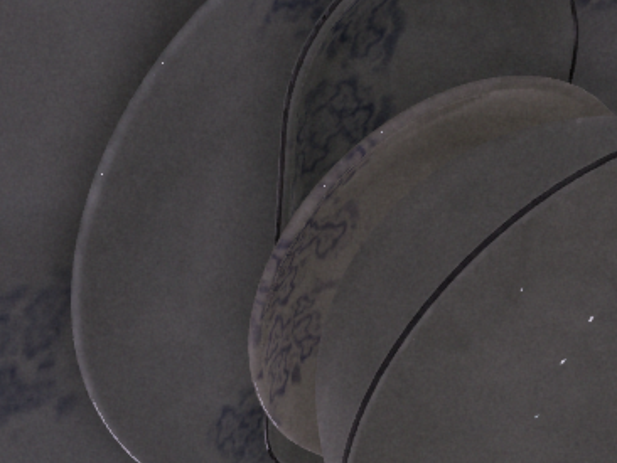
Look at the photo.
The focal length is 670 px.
The estimated distance from the white round container near [491, 403] to the spot at [511, 226] is eleven centimetres.
The estimated distance from the spot at [93, 356] to the spot at [268, 219] is six centimetres.
The estimated distance from the spot at [341, 10] to the spot at [280, 418] is ten centimetres.
The estimated distance from the spot at [319, 170] to the spot at [233, 76] is four centimetres.
The white round container near [491, 403] lies at roughly twenty centimetres from the camera.
